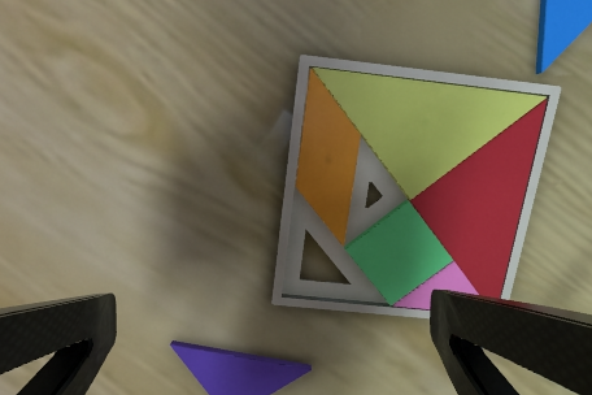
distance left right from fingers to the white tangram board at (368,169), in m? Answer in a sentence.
To line the gripper up with the white tangram board at (368,169), it needs to move 0.044 m right.

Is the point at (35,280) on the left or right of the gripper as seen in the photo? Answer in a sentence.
Compared with the jaws, the point at (35,280) is off to the left.

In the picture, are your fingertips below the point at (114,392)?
No.

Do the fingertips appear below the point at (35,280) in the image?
Yes.

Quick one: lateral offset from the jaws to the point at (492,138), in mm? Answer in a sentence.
Measured sideways from the fingers, the position of the point at (492,138) is 105 mm right.

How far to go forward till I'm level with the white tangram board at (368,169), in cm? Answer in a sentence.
To be level with the white tangram board at (368,169), the gripper must still advance 5.9 cm.

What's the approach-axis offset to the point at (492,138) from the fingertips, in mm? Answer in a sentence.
The approach-axis offset between the TCP and the point at (492,138) is 56 mm.

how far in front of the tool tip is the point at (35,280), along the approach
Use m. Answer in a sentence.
Measured along the approach axis, the fingertips are short of the point at (35,280) by 0.065 m.

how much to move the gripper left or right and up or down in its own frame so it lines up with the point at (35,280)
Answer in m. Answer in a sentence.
In the gripper frame, pointing the fingers straight at the point at (35,280) calls for a shift of 0.134 m left and 0.020 m down.

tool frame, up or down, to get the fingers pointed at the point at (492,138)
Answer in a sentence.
For pointing at the point at (492,138), the required vertical shift in the end effector's frame is up.

